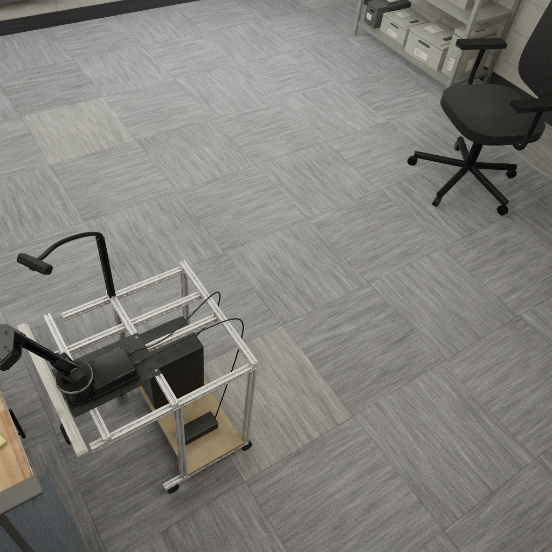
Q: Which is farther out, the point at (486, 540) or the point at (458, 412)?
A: the point at (458, 412)
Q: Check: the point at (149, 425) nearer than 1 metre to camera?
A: no
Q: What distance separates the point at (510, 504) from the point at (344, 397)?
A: around 0.70 metres
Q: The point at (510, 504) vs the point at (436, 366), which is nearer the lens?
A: the point at (510, 504)
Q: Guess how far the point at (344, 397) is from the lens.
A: around 2.28 metres
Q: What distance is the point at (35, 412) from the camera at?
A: around 2.12 metres
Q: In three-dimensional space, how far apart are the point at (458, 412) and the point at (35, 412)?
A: around 1.64 metres
